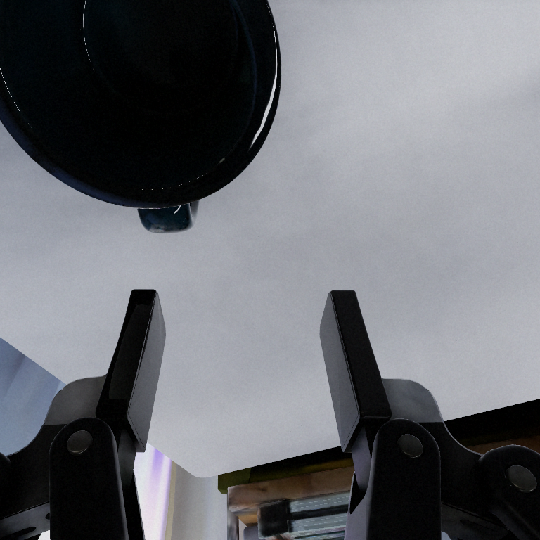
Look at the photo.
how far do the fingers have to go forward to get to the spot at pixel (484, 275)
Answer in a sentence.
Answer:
I'd say 14.4 cm.
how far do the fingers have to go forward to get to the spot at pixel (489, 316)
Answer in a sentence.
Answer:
I'd say 14.0 cm.
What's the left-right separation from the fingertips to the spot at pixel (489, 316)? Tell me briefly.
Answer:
For the spot at pixel (489, 316): 22.0 cm to the right.
